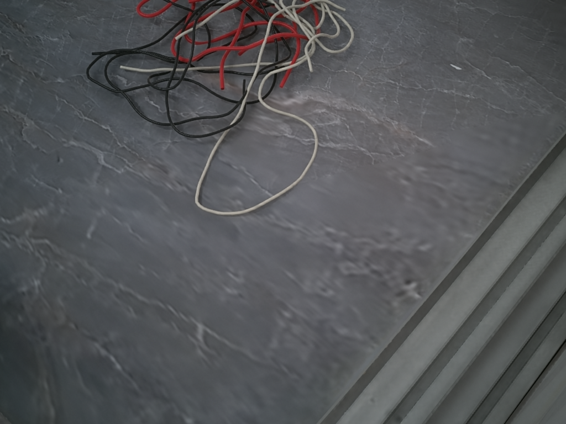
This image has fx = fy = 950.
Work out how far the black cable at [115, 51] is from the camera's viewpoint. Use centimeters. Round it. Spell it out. sixty-eight centimetres
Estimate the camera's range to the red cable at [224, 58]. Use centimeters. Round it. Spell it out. sixty-eight centimetres
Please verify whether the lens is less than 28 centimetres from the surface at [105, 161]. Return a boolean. false
